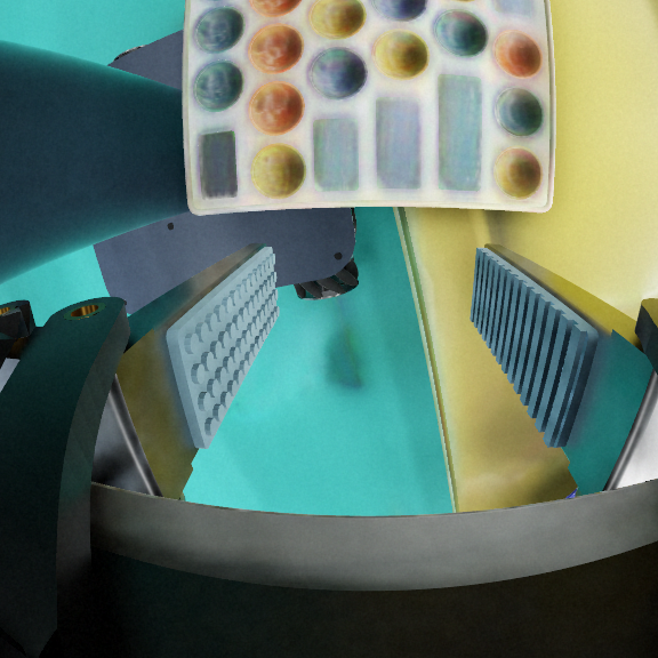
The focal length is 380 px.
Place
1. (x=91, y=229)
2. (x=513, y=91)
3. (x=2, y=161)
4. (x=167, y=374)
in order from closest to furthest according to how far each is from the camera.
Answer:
(x=167, y=374) < (x=513, y=91) < (x=2, y=161) < (x=91, y=229)

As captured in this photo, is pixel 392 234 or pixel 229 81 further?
pixel 392 234

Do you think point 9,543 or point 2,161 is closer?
point 9,543

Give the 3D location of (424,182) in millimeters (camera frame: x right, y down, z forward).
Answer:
(27, -43, 103)

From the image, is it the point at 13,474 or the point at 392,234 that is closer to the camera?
the point at 13,474

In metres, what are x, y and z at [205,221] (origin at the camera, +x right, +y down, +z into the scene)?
(-0.208, -0.177, 0.592)

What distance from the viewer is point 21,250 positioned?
157mm

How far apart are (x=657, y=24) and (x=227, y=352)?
0.188m

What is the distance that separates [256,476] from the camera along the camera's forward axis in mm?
1201

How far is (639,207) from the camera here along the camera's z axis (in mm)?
104

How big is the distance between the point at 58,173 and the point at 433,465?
119.1 centimetres

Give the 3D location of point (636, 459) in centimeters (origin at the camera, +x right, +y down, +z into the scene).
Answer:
(4.1, 1.8, 3.7)

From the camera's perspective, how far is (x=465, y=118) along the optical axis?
0.094 m

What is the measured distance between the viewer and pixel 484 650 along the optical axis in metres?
0.012

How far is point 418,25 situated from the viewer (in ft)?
0.273

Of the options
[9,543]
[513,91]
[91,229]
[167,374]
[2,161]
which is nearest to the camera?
[9,543]

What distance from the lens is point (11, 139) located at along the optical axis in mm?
116

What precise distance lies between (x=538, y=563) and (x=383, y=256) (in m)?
0.879

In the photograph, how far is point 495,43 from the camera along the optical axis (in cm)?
8.3

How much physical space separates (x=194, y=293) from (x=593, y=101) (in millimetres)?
138

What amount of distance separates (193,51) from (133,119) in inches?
6.59

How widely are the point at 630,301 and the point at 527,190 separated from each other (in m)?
0.070

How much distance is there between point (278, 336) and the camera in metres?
0.977
